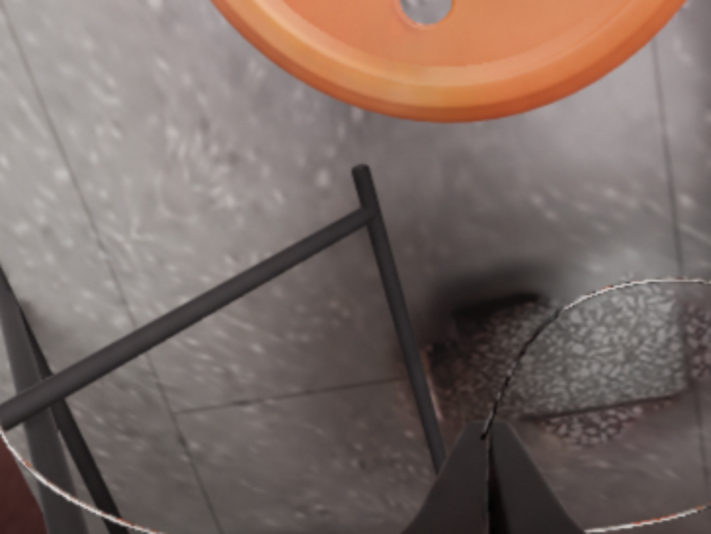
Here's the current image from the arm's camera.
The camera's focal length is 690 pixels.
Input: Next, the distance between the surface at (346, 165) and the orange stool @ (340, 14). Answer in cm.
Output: approx. 38.2 cm
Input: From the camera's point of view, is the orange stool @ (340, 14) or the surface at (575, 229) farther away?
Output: the surface at (575, 229)
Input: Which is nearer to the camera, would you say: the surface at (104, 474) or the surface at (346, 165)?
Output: the surface at (346, 165)
